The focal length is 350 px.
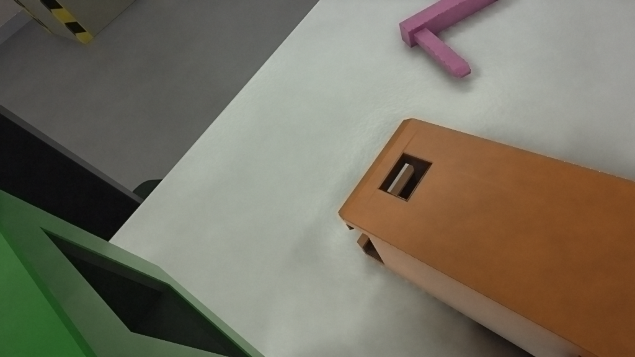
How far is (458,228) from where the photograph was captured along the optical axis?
0.087 metres

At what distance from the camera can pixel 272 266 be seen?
138 mm

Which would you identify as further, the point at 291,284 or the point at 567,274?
the point at 291,284

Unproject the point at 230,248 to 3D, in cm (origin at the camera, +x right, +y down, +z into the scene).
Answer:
(-3.7, 3.0, 15.0)

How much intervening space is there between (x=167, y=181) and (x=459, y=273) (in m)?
0.158

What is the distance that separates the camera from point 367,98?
169 mm

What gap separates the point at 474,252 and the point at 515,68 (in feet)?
0.337

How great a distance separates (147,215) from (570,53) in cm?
20.6

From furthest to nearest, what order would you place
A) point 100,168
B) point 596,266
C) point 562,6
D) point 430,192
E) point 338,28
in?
point 100,168 → point 338,28 → point 562,6 → point 430,192 → point 596,266

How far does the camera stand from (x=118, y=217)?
0.621 m

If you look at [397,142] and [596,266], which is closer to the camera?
[596,266]

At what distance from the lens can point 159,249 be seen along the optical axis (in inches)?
6.46

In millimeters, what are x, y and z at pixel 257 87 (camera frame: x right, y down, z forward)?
(-36, -54, 207)

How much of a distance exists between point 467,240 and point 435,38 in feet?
0.376

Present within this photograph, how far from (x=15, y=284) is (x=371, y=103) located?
0.155 m

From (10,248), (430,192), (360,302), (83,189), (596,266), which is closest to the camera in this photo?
(10,248)

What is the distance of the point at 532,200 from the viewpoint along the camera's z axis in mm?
84

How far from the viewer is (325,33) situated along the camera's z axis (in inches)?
8.34

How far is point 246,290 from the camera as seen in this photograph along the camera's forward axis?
0.446 feet

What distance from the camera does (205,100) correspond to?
1644 mm

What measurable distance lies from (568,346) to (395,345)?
49 mm

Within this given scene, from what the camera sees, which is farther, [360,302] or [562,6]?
[562,6]

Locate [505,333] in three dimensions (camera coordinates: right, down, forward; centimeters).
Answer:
(5.0, 4.1, 9.3)
